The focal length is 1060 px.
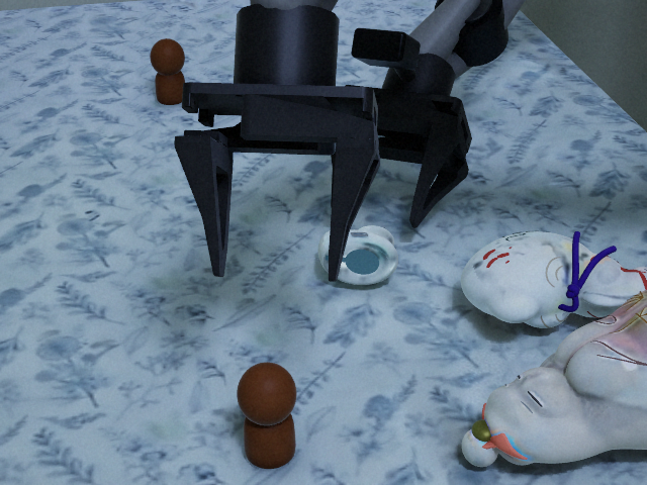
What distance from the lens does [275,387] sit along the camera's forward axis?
2.012 feet

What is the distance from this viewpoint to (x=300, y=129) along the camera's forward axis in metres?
0.55

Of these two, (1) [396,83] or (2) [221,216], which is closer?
(2) [221,216]

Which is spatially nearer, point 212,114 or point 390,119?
point 212,114

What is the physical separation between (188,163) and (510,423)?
0.24m

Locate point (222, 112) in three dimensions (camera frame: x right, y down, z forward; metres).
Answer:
(-0.058, -0.076, 0.614)

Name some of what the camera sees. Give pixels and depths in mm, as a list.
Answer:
- small brown figurine (271,386): 613 mm
- white figurine (552,288): 720 mm

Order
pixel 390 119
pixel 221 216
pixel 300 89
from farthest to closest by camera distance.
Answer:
pixel 390 119 → pixel 221 216 → pixel 300 89

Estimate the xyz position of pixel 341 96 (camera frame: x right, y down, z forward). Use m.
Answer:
(0.009, -0.076, 0.551)

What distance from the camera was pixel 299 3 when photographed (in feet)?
1.84

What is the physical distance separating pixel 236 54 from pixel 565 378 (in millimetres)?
268

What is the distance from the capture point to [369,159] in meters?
0.55

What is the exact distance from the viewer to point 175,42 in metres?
1.08

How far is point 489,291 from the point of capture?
726 millimetres

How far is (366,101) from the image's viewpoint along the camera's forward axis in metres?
0.55

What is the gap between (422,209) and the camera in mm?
835

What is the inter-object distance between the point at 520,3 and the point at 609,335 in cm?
38.5

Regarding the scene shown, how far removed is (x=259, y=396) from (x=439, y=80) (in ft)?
1.20
